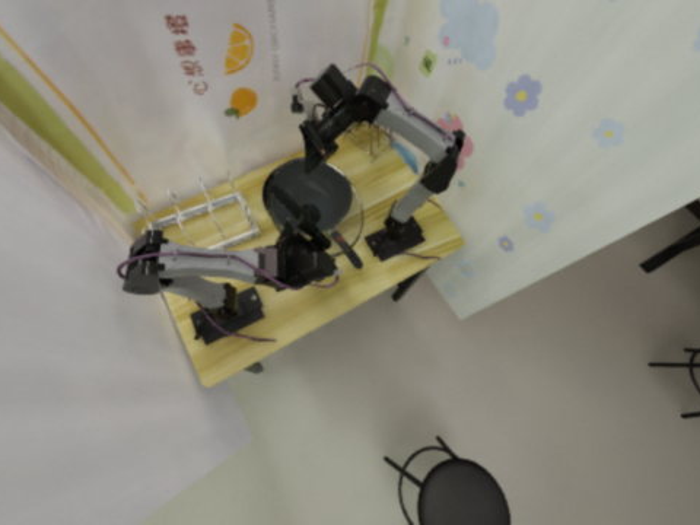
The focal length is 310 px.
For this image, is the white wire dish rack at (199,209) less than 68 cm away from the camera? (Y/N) N
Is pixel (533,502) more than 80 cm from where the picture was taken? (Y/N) Y
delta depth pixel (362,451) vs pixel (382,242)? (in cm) 40
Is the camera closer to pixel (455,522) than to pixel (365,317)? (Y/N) Y
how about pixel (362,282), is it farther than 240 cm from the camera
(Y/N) N
